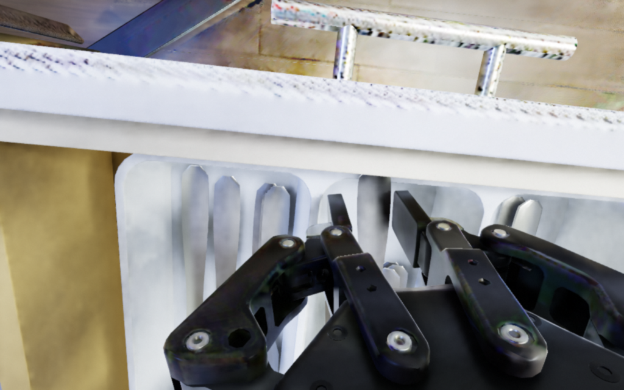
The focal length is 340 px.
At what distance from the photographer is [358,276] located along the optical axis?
0.094 meters

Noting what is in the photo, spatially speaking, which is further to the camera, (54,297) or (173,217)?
(173,217)

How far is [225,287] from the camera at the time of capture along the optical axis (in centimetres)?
9.9

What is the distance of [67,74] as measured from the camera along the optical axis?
99 millimetres

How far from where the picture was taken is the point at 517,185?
139 mm

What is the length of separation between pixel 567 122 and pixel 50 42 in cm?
80.5

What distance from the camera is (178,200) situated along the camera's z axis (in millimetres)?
219

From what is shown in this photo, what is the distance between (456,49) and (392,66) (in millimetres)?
175

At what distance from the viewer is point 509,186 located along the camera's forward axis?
139 mm

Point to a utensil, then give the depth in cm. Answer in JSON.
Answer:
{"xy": [228, 251], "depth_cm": 22.9}

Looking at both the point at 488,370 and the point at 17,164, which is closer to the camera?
the point at 488,370

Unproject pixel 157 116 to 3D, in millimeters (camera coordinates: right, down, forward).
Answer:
(-48, -24, 103)

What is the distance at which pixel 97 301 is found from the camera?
8.30 inches

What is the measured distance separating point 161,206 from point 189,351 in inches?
5.84

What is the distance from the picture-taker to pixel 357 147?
13.2cm

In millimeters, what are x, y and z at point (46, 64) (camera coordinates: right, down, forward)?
(-77, -38, 98)

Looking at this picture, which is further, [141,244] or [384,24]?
[141,244]

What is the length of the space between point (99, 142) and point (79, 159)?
7.0cm
